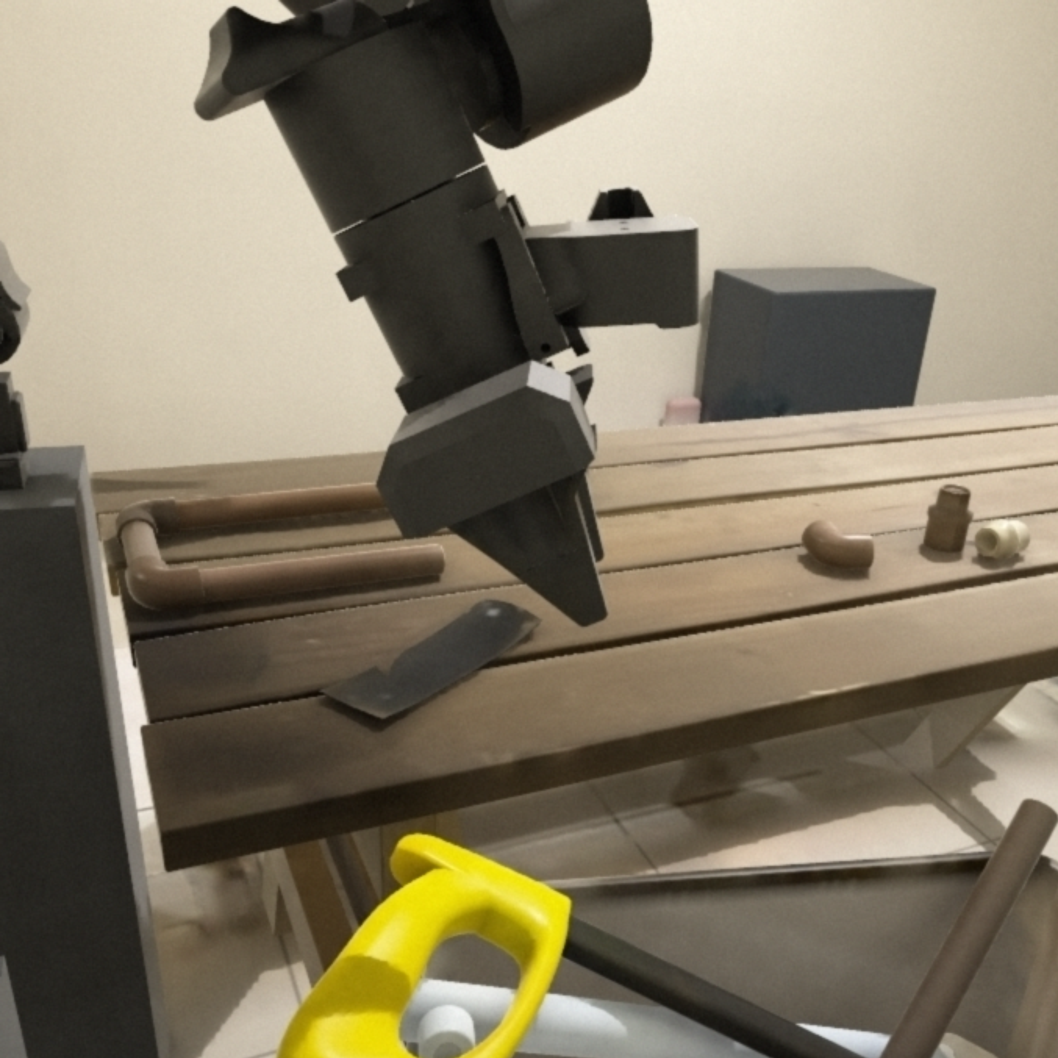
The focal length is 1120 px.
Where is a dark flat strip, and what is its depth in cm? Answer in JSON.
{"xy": [436, 660], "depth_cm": 65.7}
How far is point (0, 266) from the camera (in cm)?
80.4
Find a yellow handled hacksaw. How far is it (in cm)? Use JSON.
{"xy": [357, 1043], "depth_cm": 38.8}
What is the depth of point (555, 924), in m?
0.49
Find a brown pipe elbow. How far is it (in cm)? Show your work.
Pixel: (829, 539)
Edges: (801, 536), (873, 556)
Apparent size = sqrt((873 - 801)**2 + (556 - 536)**2) = 75 px
True size ~ 5.6 cm
Distance = focal length * true size / apparent size = 1120 * 5.6 / 75 = 83.6 cm
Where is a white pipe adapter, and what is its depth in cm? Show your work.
Pixel: (1004, 546)
Edges: (975, 539), (1029, 539)
Apparent size = 1029 - 975 = 54 px
True size ~ 4.3 cm
Distance = focal length * true size / apparent size = 1120 * 4.3 / 54 = 89.2 cm
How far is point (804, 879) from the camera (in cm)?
58.7
